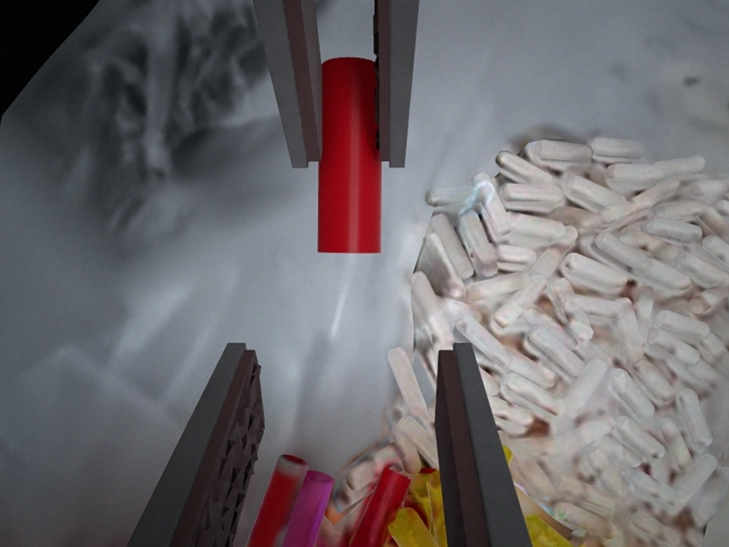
**Question:** need distance the red cylinder at x=371, y=520 to the purple cylinder at x=308, y=502
(Unit: mm) Answer in JSON.
**Answer:** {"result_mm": 28}

**Question:** Say whether the red cylinder at x=371, y=520 is located less than 320 mm from the camera that shot this. Answer in JSON.
**Answer:** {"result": true}

**Question:** how far the surface at x=234, y=465 from the beige rod at x=479, y=247
(Unit: mm) Answer in JSON.
**Answer:** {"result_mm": 190}

**Question:** distance from camera to the beige rod at x=479, y=247 (mm)? Answer in JSON.
**Answer:** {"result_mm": 264}

**Question:** What's the as-the-crow-flies distance from the surface at x=588, y=395 to the surface at x=232, y=105 (mm)? Answer in JSON.
**Answer:** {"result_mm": 213}

